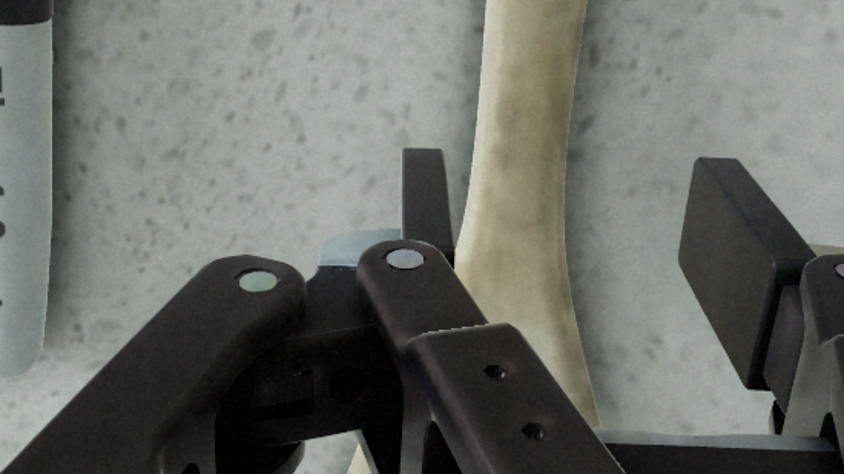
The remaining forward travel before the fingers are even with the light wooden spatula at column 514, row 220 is 35 mm.
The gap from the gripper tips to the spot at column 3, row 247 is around 122 mm.
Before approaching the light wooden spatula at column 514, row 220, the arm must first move 2 mm to the left and 22 mm down.
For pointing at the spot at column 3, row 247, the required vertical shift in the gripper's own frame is down.
